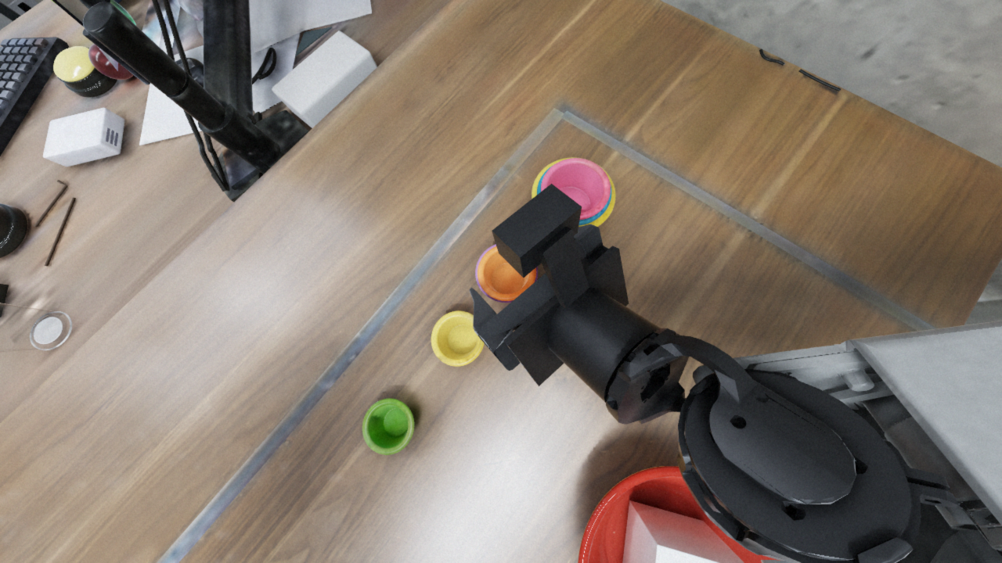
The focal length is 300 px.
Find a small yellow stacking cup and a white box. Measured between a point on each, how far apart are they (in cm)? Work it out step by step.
Small yellow stacking cup: pixel (459, 346), depth: about 32.7 cm
White box: pixel (96, 127), depth: about 46.9 cm
Gap across the image: about 67.3 cm
Depth gap = 46.9 - 32.7 = 14.2 cm
Distance = sqrt(gap across the image^2 + depth gap^2) = sqrt(67.3^2 + 14.2^2) = 68.8 cm
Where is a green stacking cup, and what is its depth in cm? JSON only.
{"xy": [391, 427], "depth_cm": 31.2}
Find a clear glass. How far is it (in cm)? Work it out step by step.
Location: (25, 335)
Edge pixels: (36, 309), (36, 350)
Apparent span = 350 - 309 = 41 px
Physical span: about 5.5 cm
Distance = focal length * physical span / apparent span = 300 * 5.5 / 41 = 40.2 cm
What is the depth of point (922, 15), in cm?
29.5
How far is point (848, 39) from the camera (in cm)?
33.8
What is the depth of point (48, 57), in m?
0.53
